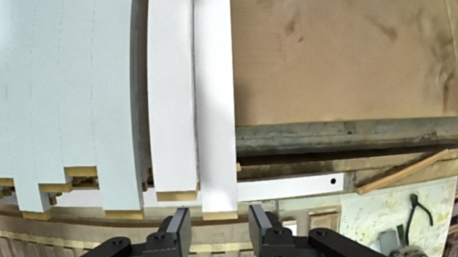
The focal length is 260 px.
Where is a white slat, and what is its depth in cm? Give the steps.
Pixel: (213, 47)
Opposite edges: (194, 61), (232, 60)
Apparent size = sqrt((232 - 194)^2 + (61 - 60)^2) = 38 px
Actual size: about 2.2 cm
Distance = focal length * actual size / apparent size = 260 * 2.2 / 38 = 15.1 cm
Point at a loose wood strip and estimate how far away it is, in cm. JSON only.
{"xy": [404, 171], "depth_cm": 31.9}
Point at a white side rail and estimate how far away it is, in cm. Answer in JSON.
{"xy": [291, 190], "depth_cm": 29.5}
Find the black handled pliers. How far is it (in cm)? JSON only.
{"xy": [414, 196], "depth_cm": 42.3}
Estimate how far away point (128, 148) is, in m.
0.13
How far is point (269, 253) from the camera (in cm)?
8.2
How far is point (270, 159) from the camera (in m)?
0.36
